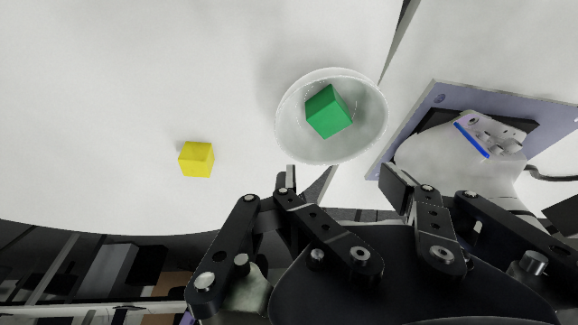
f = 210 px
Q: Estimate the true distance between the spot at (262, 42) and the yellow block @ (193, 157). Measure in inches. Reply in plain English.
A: About 9 in, straight-line.
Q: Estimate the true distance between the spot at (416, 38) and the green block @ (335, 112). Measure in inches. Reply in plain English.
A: About 6 in, straight-line.
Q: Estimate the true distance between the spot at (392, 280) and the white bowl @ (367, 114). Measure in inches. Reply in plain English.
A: About 11 in, straight-line.
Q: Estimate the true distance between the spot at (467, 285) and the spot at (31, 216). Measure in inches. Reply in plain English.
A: About 39 in, straight-line.
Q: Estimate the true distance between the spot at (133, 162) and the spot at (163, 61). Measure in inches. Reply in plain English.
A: About 10 in, straight-line.
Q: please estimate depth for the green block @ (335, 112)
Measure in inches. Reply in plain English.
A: That's 11 in.
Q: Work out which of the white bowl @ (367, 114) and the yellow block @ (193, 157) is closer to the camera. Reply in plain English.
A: Should be the white bowl.
